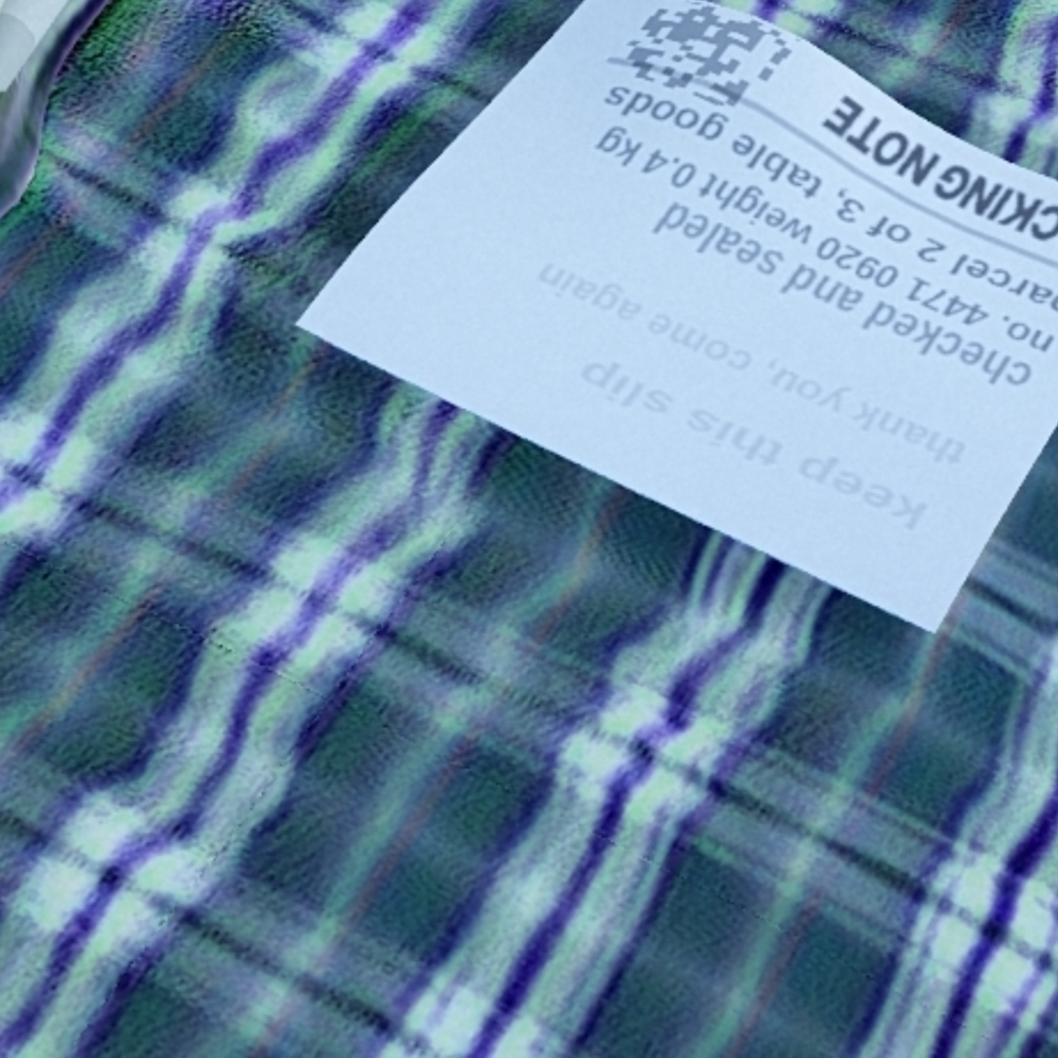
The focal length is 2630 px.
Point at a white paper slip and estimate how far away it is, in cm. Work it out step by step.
Location: (708, 173)
Edges: (459, 137), (1051, 433)
Size in pixels = √((1051 - 459)² + (433 - 137)²) = 662 px
Real size ≈ 8.0 cm
Distance from the camera = focal length · real size / size in pixels = 2630 · 8.0 / 662 = 31.8 cm
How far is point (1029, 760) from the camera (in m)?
0.274
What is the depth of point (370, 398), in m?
0.300
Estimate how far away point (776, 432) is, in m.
0.295
